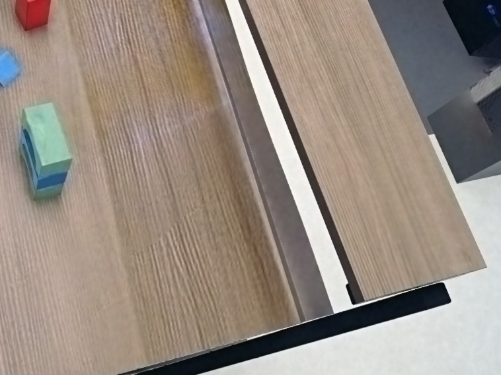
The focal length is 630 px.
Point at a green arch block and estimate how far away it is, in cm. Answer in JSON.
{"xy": [56, 152], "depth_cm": 57.5}
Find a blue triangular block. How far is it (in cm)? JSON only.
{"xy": [8, 67], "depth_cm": 68.8}
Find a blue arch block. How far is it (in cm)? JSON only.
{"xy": [61, 179], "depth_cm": 61.5}
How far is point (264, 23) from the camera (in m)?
0.65
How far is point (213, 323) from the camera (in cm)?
63.5
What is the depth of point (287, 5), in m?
0.67
